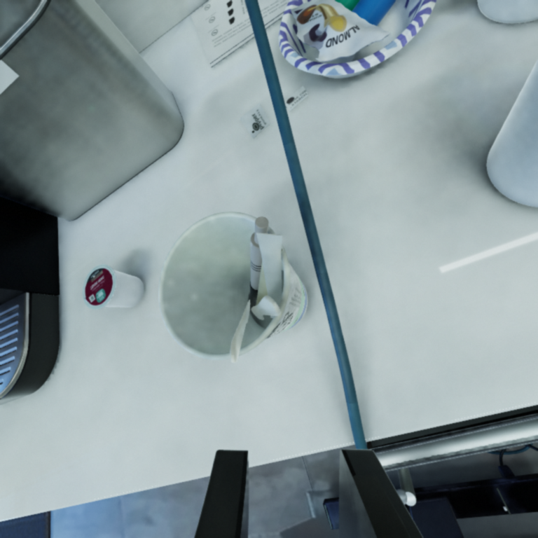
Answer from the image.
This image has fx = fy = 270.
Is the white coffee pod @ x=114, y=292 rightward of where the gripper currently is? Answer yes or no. No
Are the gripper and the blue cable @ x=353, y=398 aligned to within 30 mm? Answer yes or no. No
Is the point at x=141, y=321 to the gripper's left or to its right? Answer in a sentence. The lateral correction needed for the point at x=141, y=321 is to the left.
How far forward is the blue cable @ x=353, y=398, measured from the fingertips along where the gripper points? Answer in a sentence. The forward offset of the blue cable @ x=353, y=398 from the gripper's fingertips along the tool axis is 12.9 cm.
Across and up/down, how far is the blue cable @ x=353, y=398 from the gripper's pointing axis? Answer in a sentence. It's 5.3 cm right and 4.3 cm down in the gripper's frame.
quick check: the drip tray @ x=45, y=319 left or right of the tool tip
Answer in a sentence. With the gripper as reference, the drip tray @ x=45, y=319 sits to the left.
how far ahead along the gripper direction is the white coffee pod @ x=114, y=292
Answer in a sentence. The fingertips would draw level with the white coffee pod @ x=114, y=292 after a forward move of 22.2 cm.
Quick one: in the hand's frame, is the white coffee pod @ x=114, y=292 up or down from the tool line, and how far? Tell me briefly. Move 2.3 cm up.
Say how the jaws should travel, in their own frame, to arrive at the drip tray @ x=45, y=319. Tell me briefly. It's 29.8 cm left, 1.9 cm down and 29.0 cm forward.
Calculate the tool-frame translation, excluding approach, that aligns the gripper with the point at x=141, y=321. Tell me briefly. It's 15.7 cm left and 1.6 cm down.
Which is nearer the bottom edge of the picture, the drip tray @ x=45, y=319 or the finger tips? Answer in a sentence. The finger tips are closer to the bottom edge than the drip tray @ x=45, y=319.
